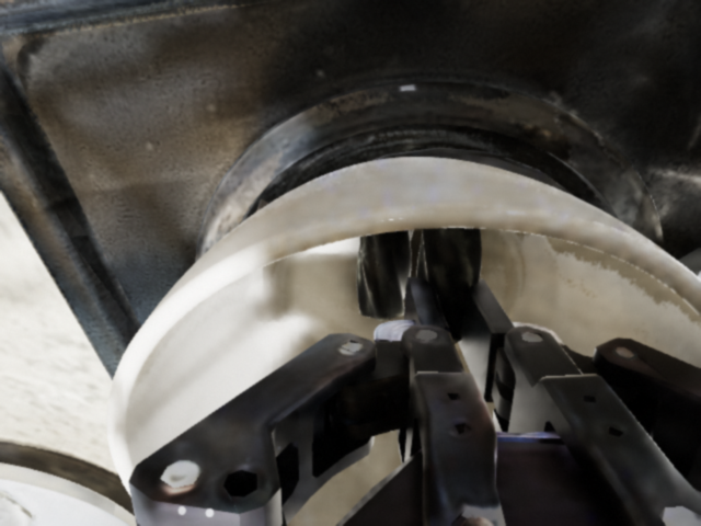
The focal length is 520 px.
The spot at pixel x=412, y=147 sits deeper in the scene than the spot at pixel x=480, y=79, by 3 cm.
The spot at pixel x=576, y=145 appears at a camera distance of 17 cm.
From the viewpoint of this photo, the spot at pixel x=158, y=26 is 16 cm away.
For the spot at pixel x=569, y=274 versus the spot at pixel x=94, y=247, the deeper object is the spot at pixel x=94, y=247.
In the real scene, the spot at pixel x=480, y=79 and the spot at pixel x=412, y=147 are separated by 4 cm, point to point.
